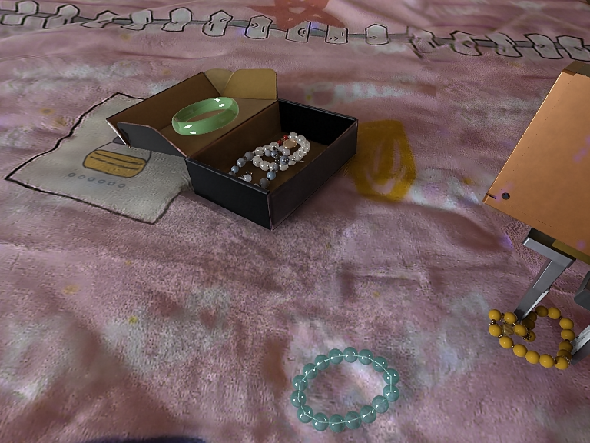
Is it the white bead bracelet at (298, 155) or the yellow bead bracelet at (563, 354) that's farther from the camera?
The white bead bracelet.
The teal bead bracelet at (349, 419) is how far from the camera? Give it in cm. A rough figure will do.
26 cm.
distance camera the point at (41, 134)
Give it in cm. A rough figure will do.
44 cm.
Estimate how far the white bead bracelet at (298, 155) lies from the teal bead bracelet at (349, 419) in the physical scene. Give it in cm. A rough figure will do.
25 cm.
